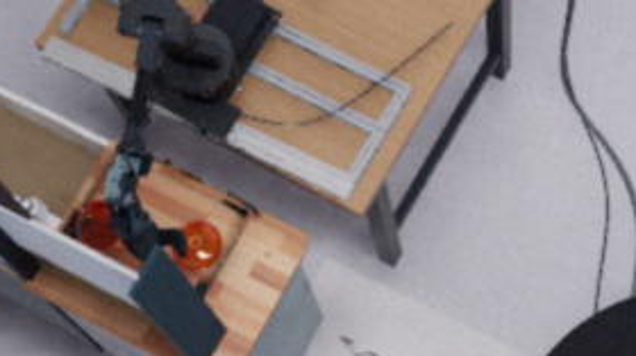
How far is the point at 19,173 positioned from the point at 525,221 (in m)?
0.991

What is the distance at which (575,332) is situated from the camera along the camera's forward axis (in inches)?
112.52

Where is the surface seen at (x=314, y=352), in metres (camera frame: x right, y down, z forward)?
(-0.007, 0.337, 2.928)

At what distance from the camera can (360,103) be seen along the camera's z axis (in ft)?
8.286

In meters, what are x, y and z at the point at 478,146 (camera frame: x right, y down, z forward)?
(0.321, -0.064, 3.030)

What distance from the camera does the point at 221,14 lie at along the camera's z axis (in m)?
2.527

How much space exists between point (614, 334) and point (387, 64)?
71.5 centimetres

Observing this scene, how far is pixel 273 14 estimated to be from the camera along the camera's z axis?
8.394 feet

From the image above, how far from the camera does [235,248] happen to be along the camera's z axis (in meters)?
2.456

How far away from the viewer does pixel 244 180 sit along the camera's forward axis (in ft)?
10.049

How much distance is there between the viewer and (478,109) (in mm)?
3056

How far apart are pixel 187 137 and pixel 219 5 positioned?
2.038 feet

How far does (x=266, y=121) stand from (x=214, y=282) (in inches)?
10.95

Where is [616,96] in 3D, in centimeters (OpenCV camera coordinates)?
(59.8, -16.4, 303.2)

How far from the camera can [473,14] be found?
100.62 inches

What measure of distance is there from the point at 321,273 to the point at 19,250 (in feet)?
2.529

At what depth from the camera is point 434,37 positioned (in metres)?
2.534
